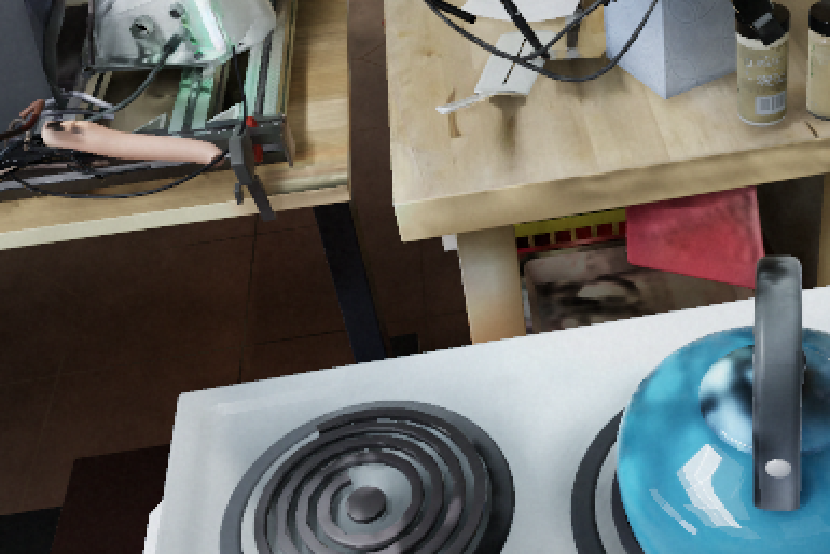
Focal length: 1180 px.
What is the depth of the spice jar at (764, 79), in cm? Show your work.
Real span ≈ 4.5 cm
Edge pixels: (737, 79), (786, 79)
Span in pixels = 786 - 737 = 49 px
Distance = focal length · real span / span in pixels = 1180 · 4.5 / 49 = 108.4 cm
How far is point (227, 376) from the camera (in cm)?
226.4
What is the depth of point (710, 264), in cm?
115.0
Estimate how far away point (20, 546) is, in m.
1.879
